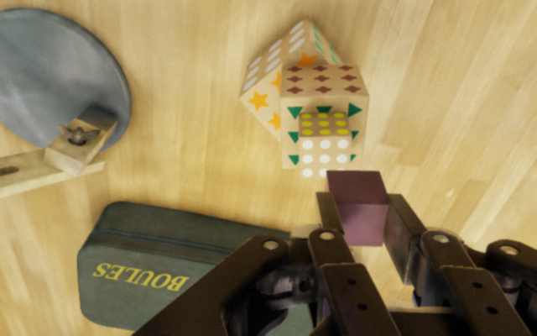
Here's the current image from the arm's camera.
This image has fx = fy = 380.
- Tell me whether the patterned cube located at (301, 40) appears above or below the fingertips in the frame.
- Above.
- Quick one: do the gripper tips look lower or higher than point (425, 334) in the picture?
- Higher.
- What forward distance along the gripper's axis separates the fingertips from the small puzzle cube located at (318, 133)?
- Approximately 5.2cm.
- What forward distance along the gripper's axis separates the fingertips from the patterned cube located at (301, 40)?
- Approximately 13.5cm.
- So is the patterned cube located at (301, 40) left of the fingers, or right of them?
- Left.
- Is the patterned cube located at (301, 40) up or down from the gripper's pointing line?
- Up.
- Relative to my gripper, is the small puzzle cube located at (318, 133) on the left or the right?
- Left.
